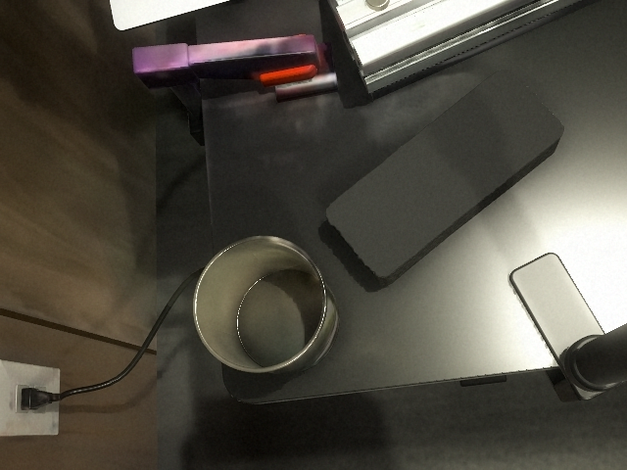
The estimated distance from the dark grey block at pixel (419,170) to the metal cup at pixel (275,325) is 11.7 cm.
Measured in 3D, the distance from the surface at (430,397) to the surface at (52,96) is 75.4 cm.
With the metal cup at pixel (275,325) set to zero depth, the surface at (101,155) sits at 75.7 cm.
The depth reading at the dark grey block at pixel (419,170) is 39.8 cm.
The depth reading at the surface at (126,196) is 126.2 cm.
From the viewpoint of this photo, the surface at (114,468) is 110.8 cm away.
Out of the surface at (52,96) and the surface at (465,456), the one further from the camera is the surface at (465,456).
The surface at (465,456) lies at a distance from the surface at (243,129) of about 91.2 cm.
